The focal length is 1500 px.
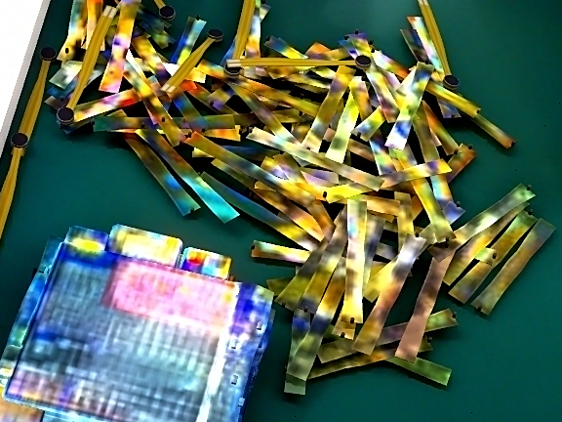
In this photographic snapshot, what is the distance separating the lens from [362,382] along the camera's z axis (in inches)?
11.82

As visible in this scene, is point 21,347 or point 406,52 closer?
point 21,347

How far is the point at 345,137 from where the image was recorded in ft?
1.088

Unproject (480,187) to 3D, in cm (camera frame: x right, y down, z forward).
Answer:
(4.5, -0.5, 33.7)

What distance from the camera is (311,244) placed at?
316mm

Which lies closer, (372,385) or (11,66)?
(372,385)

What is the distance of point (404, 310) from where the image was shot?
0.313 metres

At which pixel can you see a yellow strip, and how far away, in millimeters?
(86,69), 333 millimeters

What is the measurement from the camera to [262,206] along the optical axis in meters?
0.325

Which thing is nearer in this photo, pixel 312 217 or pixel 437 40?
pixel 312 217

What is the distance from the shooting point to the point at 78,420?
26.4 cm

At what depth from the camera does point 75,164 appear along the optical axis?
32.6cm

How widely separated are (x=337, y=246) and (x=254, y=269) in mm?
18

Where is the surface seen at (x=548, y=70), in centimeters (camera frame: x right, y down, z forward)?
(6.5, -3.4, 36.4)

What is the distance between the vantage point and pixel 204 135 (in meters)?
0.329

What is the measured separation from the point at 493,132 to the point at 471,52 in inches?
1.12

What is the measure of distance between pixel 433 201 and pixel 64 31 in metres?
0.096

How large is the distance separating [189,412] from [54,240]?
4.6cm
